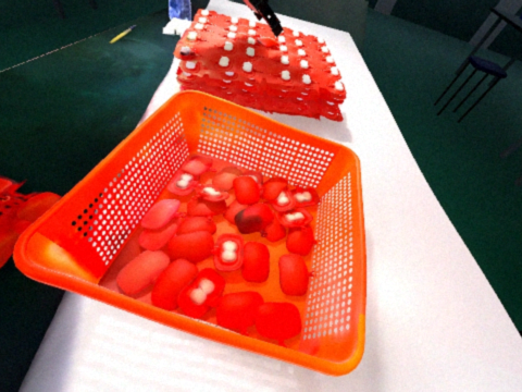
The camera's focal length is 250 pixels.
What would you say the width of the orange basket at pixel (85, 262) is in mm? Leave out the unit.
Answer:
276
